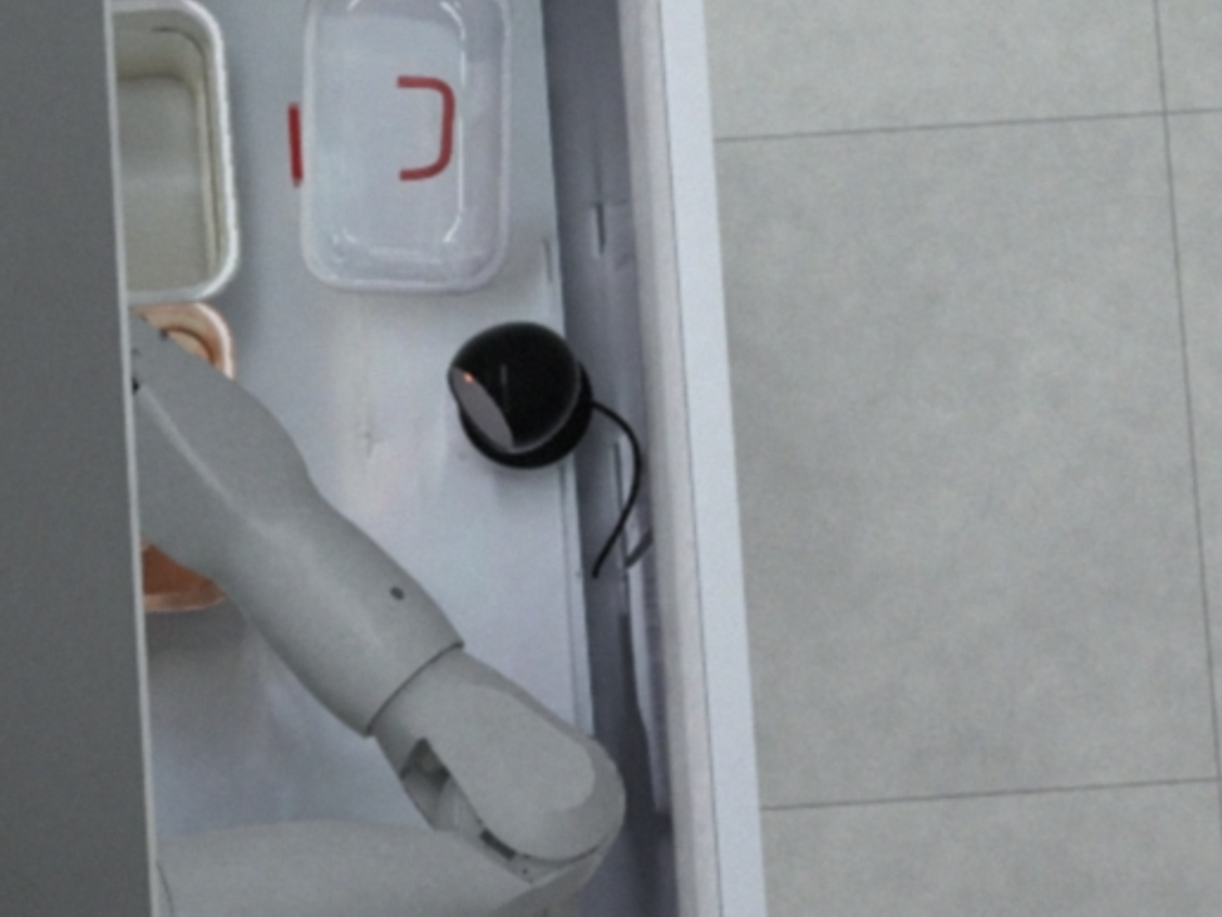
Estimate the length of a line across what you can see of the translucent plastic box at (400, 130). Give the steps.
True span ≈ 16.5 cm
Edges: (288, 130), (510, 130)
Span in pixels = 510 − 288 = 222 px
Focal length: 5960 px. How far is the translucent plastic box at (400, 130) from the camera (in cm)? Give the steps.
Distance = focal length × true span ÷ span in pixels = 5960 × 16.5 ÷ 222 = 443.0 cm
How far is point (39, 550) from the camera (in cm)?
239.6
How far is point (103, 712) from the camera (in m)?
2.386
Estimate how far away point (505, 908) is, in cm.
399.5
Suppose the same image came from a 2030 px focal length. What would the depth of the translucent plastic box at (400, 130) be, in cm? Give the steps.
Distance = focal length × true span ÷ span in pixels = 2030 × 16.5 ÷ 222 = 150.9 cm
